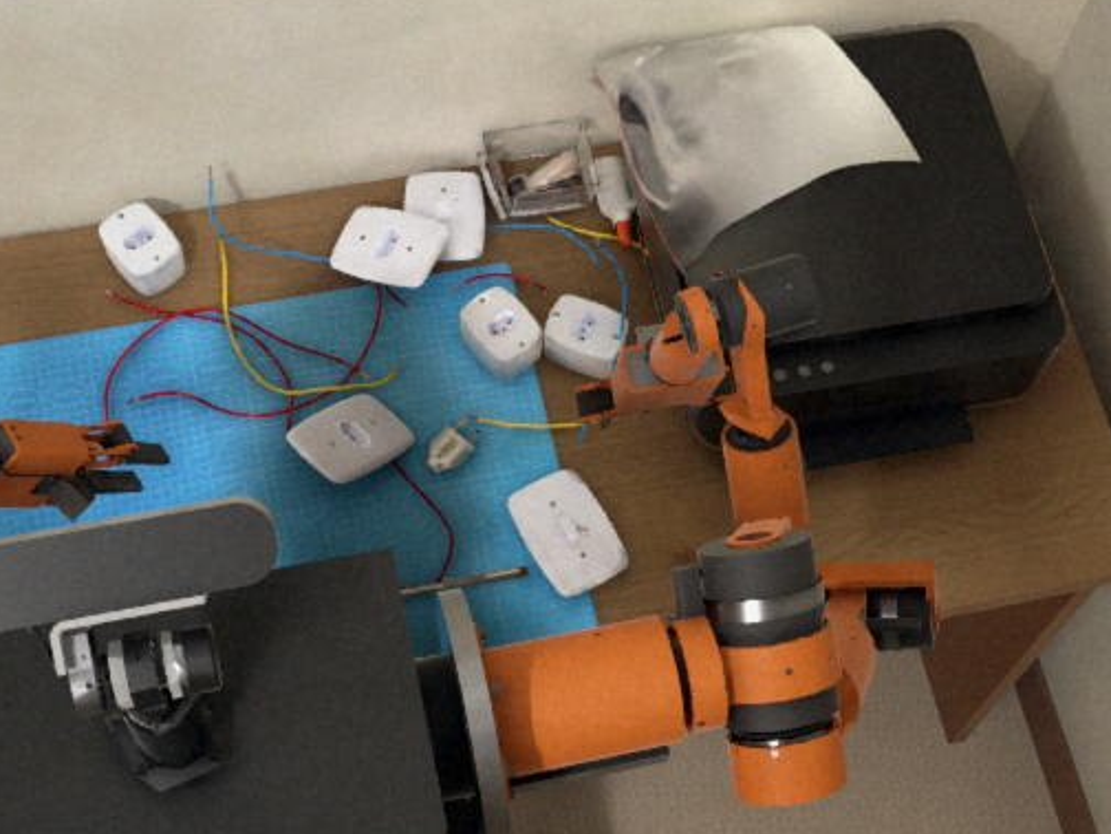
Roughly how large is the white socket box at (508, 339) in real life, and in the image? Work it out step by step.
True span ≈ 8.9 cm
Edge pixels: (470, 302), (532, 363)
Span in pixels = √((532 - 470)² + (363 - 302)²) = 87 px
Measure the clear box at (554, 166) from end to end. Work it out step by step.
True span ≈ 12.2 cm
Edge pixels: (483, 177), (594, 160)
Span in pixels = √((594 - 483)² + (177 - 160)²) = 112 px
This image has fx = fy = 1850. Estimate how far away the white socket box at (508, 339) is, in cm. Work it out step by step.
Depth = focal length · true span / span in pixels = 1850 · 8.9 / 87 = 189.3 cm
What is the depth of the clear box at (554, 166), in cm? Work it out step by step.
Depth = focal length · true span / span in pixels = 1850 · 12.2 / 112 = 201.5 cm
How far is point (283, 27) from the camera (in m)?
1.75
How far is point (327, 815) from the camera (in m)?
1.03
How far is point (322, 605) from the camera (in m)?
1.08
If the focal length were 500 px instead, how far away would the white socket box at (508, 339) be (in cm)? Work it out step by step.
Depth = focal length · true span / span in pixels = 500 · 8.9 / 87 = 51.1 cm
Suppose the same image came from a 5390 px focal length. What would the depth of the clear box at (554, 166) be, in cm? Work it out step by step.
Depth = focal length · true span / span in pixels = 5390 · 12.2 / 112 = 587.1 cm
